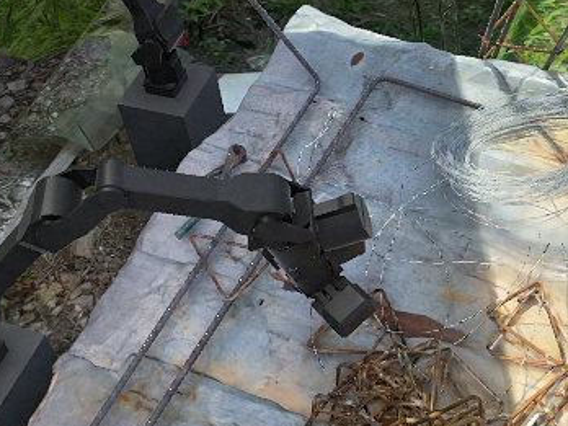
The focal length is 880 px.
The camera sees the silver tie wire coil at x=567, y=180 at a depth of 4 ft.
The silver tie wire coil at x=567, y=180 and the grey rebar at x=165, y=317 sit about 2 ft from each other.
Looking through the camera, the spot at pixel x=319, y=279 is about 4 ft away.
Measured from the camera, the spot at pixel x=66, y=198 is 3 ft away.
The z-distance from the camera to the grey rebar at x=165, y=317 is 4 ft.
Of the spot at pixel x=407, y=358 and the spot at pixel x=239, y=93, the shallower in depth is the spot at pixel x=407, y=358.
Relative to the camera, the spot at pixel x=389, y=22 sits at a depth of 10 ft.
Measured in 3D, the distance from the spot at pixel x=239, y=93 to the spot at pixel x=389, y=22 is 2 ft.
